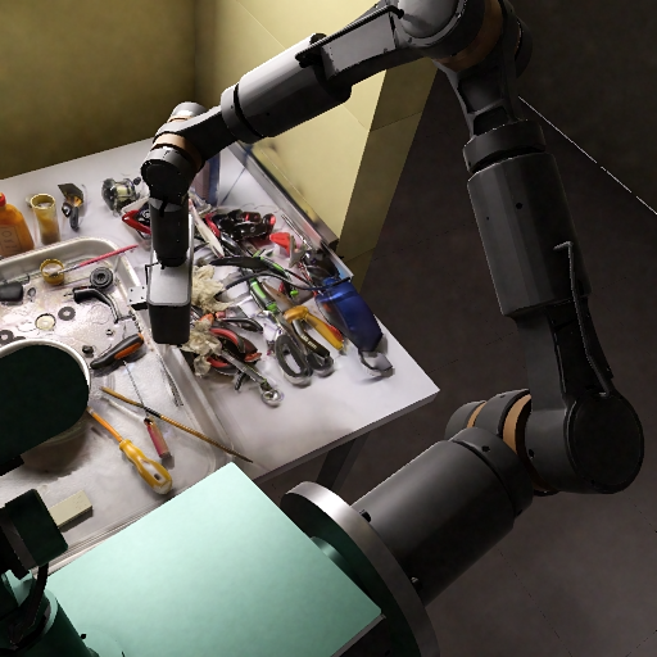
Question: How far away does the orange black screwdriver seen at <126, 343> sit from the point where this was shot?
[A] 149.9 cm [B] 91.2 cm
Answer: B

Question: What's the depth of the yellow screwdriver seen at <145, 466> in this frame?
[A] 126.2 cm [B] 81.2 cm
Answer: B

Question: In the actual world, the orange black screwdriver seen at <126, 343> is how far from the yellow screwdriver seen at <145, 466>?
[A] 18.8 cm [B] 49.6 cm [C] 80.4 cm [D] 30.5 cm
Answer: A

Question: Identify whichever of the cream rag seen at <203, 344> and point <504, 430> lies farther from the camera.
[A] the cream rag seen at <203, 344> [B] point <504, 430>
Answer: A

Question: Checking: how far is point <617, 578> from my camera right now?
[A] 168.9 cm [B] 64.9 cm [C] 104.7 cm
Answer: A

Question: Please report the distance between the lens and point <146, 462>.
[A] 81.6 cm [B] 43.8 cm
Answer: A

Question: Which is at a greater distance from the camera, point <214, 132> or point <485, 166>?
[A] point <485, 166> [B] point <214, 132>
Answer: B

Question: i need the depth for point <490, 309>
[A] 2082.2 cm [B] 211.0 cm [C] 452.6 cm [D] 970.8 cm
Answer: B

